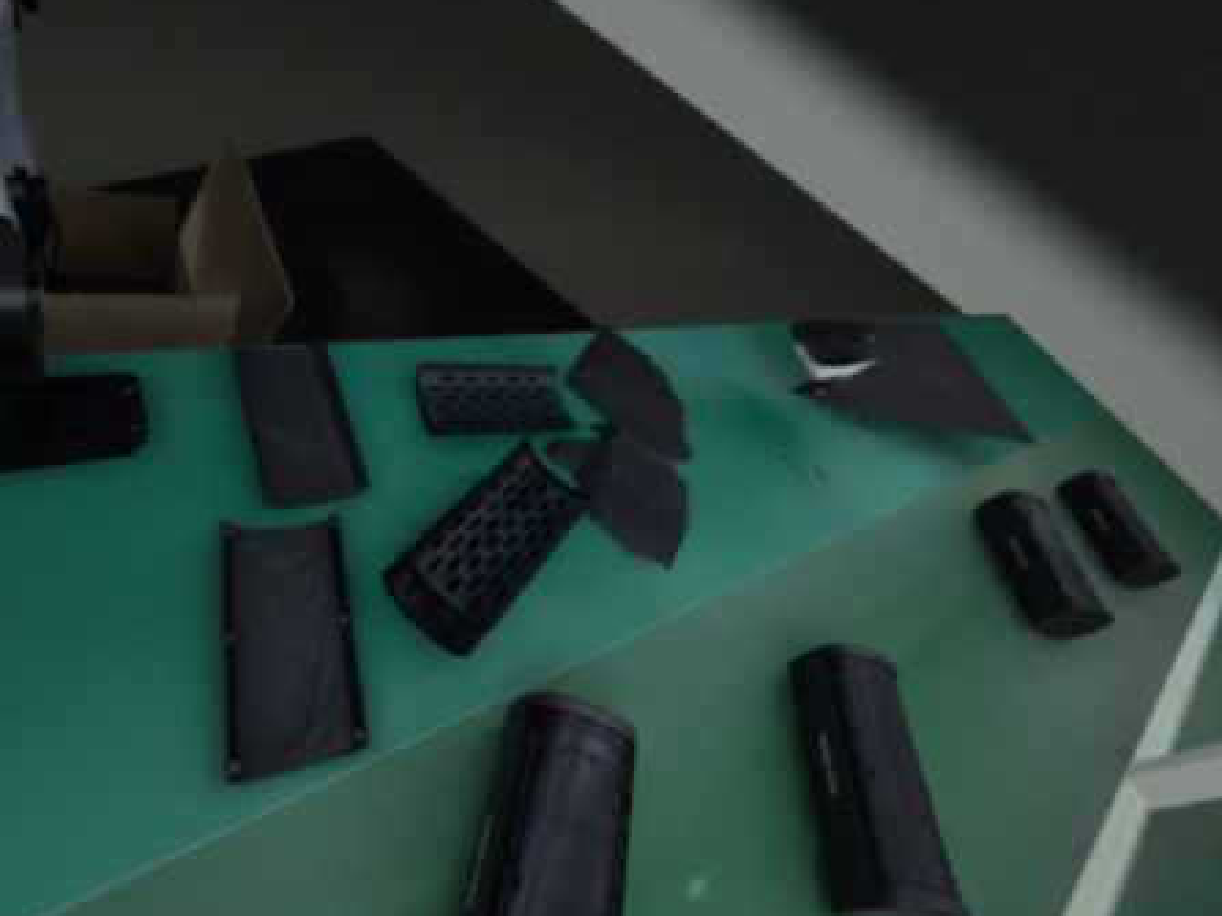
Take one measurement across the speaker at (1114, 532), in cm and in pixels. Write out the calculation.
Real size ~ 10.6 cm
Edge pixels: (1093, 548), (1139, 514)
Apparent size = sqrt((1139 - 1093)**2 + (548 - 514)**2) = 57 px
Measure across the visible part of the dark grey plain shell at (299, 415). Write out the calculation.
Real size ~ 9.0 cm
Edge pixels: (248, 426), (347, 405)
Apparent size = sqrt((347 - 248)**2 + (426 - 405)**2) = 101 px
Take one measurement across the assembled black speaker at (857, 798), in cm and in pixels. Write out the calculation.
Real size ~ 10.0 cm
Edge pixels: (814, 812), (923, 778)
Apparent size = sqrt((923 - 814)**2 + (812 - 778)**2) = 114 px
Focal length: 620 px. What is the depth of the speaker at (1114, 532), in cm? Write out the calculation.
Distance = focal length * real size / apparent size = 620 * 10.6 / 57 = 115.3 cm
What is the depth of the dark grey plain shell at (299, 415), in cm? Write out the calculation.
Distance = focal length * real size / apparent size = 620 * 9.0 / 101 = 55.2 cm
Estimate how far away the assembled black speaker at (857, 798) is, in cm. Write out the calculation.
Distance = focal length * real size / apparent size = 620 * 10.0 / 114 = 54.4 cm
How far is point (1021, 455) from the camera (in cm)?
135.5
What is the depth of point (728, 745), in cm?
58.5
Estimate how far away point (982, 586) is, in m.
0.95
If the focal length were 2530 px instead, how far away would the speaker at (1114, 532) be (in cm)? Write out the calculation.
Distance = focal length * real size / apparent size = 2530 * 10.6 / 57 = 470.5 cm
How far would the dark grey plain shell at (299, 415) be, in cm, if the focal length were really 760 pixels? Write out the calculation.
Distance = focal length * real size / apparent size = 760 * 9.0 / 101 = 67.7 cm
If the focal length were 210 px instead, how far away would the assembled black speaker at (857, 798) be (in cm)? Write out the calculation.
Distance = focal length * real size / apparent size = 210 * 10.0 / 114 = 18.4 cm
